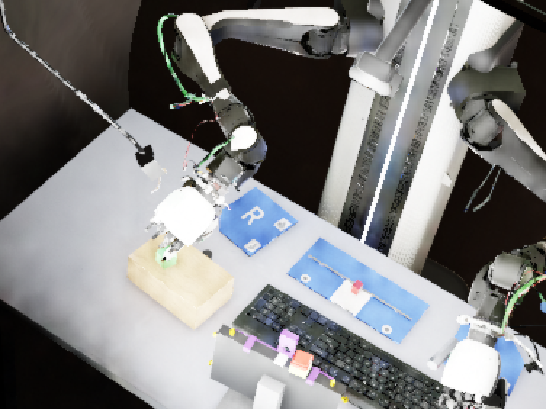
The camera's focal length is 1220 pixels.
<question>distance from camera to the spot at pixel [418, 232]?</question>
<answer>9.0 ft</answer>
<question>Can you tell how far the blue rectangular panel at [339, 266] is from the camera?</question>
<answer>8.4 ft</answer>
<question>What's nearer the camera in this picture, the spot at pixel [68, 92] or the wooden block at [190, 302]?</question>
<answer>The wooden block at [190, 302]</answer>
